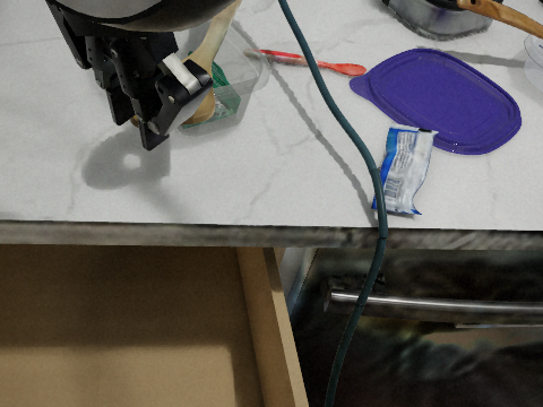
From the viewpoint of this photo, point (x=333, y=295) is 73.2 cm away.
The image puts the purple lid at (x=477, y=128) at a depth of 82.4 cm.
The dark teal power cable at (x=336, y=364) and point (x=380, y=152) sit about 22.2 cm from each other.
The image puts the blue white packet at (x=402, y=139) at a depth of 76.5 cm.
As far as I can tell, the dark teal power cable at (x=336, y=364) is 72.6 cm from the camera.
